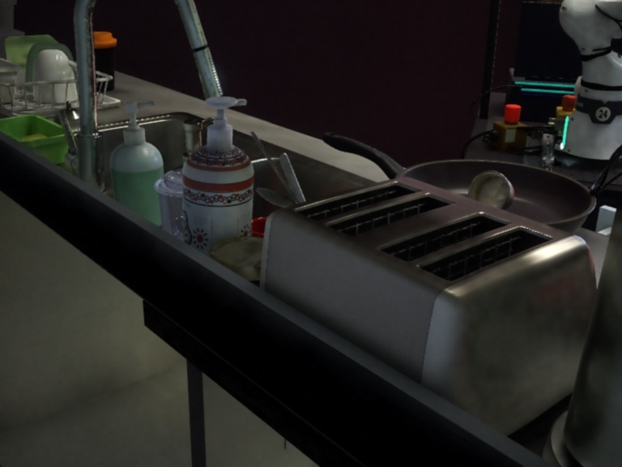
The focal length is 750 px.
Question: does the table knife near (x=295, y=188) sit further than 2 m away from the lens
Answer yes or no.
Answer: No

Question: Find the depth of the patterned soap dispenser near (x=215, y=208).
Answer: About 0.89 m

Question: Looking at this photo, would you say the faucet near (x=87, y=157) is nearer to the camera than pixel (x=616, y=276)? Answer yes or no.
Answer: No

